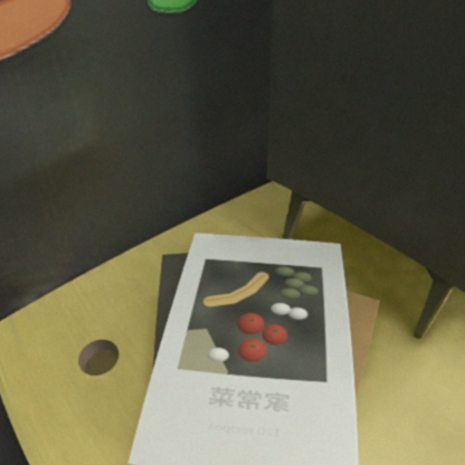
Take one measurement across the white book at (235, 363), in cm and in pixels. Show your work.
Actual span ≈ 16.7 cm
Edges: (156, 357), (353, 372)
Apparent span = sqrt((353 - 156)^2 + (372 - 357)^2) = 198 px
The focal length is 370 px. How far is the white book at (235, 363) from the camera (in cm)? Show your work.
Depth = focal length * actual span / apparent span = 370 * 16.7 / 198 = 31.2 cm
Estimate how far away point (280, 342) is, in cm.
32.2
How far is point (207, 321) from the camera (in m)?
0.339
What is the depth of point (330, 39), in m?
0.326
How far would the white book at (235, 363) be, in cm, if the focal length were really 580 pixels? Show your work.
Depth = focal length * actual span / apparent span = 580 * 16.7 / 198 = 48.9 cm
